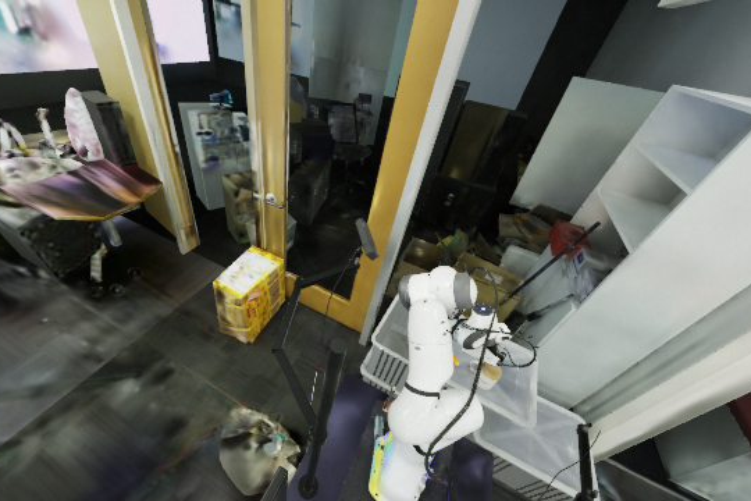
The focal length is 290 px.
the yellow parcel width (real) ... 0.65 m
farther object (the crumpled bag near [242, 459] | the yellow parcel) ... the yellow parcel
